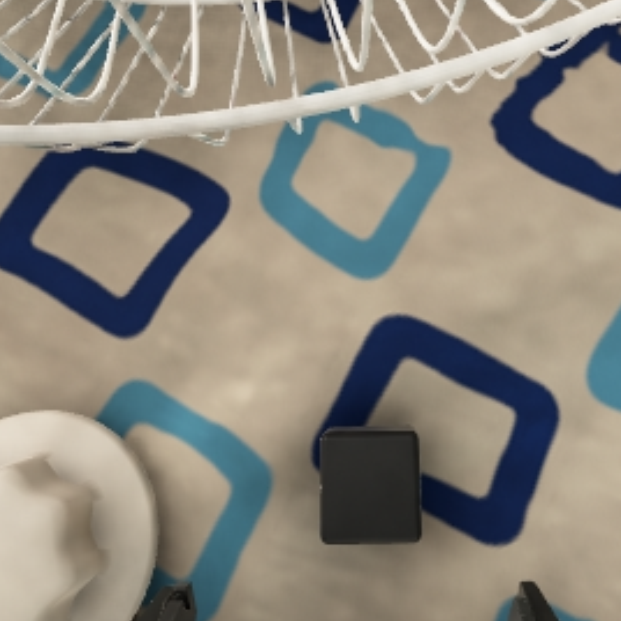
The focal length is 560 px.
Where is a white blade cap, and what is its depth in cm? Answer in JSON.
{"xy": [59, 585], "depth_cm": 11.1}
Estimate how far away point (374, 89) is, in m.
0.084
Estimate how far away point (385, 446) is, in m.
0.117
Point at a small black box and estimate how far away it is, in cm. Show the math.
Position in the image: (355, 501)
Edge pixels: (320, 484), (421, 484)
Size in pixels = 421 - 320 = 101 px
True size ≈ 2.1 cm
Distance = focal length · true size / size in pixels = 560 · 2.1 / 101 = 11.6 cm
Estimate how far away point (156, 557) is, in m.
0.129
